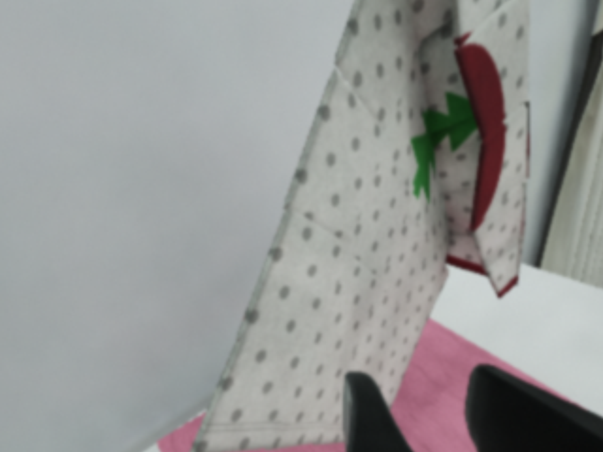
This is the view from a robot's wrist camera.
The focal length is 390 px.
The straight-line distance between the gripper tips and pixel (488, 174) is 27 cm.
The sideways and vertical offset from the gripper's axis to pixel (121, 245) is 22 cm left and 5 cm down.
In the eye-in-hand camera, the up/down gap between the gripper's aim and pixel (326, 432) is 16 cm down.
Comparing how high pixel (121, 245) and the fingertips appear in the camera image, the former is higher.
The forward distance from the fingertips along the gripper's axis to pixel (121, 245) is 37 cm.
